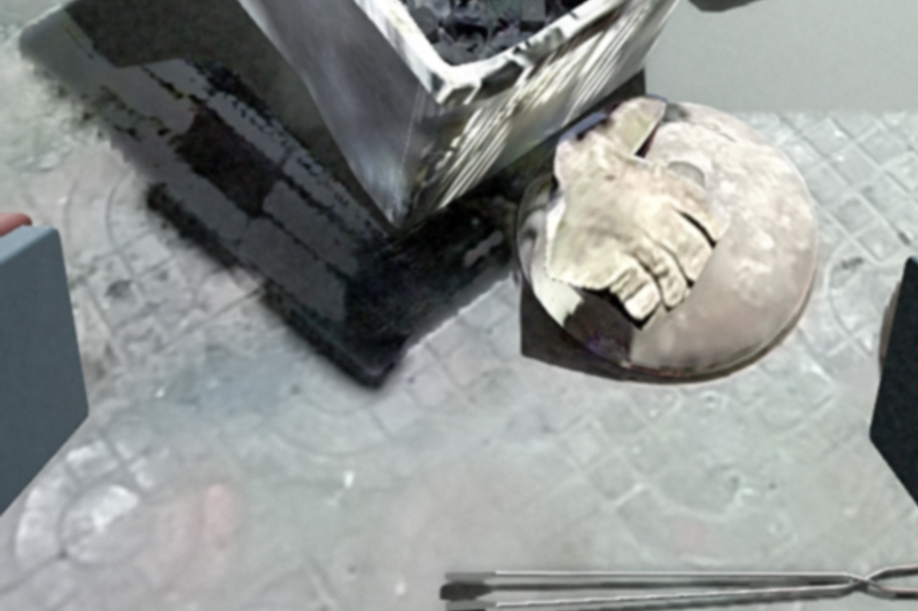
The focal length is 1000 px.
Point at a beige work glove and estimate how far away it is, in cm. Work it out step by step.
Pixel: (609, 217)
Edge pixels: (555, 159), (713, 248)
Size in the image = √((713 - 555)² + (248 - 159)²) = 181 px
Actual size ≈ 16.4 cm
Depth = focal length · actual size / size in the image = 1000 · 16.4 / 181 = 90.6 cm
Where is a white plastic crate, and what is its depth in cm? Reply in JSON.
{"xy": [379, 60], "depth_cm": 80.7}
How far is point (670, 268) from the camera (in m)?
0.89
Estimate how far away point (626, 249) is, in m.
0.88
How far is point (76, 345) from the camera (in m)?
0.10
